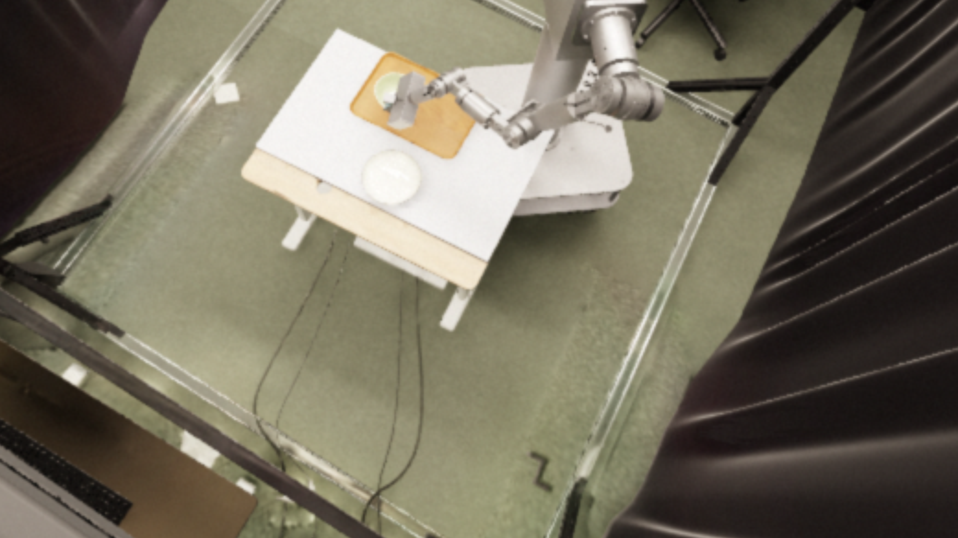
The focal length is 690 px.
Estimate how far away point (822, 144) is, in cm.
290.3
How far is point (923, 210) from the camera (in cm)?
176.9
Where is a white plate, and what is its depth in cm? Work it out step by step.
Location: (389, 181)
Endpoints: (371, 156), (411, 197)
Size in the image = sqrt((411 - 371)^2 + (197 - 156)^2) = 57 px
Actual size ≈ 17.8 cm
Distance = focal length * actual size / size in the image = 690 * 17.8 / 57 = 215.5 cm
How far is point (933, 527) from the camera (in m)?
1.06
